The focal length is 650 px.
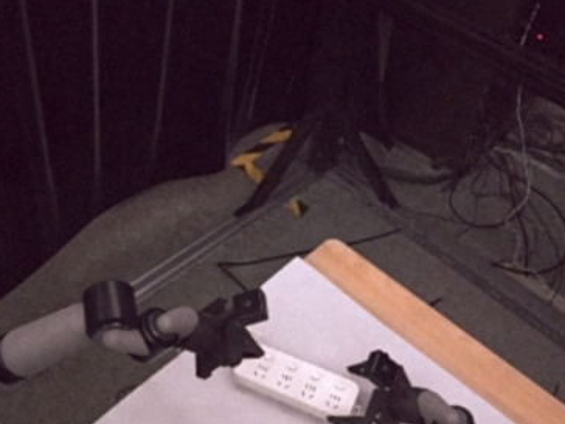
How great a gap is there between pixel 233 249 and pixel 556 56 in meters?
1.435

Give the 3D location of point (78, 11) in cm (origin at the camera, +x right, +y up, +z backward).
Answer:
(-44.8, 43.9, -144.3)

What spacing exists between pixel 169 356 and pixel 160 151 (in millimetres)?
674

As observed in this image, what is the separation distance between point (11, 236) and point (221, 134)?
0.722 meters

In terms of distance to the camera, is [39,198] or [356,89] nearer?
[39,198]

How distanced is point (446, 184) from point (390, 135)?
10.46 inches

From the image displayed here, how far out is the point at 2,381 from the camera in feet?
2.654

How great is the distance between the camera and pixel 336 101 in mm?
2042

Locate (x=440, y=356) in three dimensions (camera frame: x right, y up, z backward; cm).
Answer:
(27.7, -25.4, -112.8)

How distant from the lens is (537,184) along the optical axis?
2322 mm

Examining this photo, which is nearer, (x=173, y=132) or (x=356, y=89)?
(x=173, y=132)

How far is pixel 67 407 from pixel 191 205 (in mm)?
779

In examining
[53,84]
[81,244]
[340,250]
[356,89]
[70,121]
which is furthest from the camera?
[356,89]

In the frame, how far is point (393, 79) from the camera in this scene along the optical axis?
7.260ft

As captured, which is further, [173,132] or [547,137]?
[547,137]

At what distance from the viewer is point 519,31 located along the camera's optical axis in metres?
2.504

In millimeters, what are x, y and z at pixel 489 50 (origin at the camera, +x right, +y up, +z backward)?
(485, 377, -1540)

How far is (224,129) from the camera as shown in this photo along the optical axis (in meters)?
2.120

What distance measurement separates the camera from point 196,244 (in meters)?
2.002

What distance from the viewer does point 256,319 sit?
83.5cm

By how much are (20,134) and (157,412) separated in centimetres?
83.1

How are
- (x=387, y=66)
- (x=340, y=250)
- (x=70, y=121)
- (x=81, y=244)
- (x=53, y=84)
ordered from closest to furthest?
(x=340, y=250) → (x=53, y=84) → (x=70, y=121) → (x=81, y=244) → (x=387, y=66)

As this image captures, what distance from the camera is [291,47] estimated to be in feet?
7.053
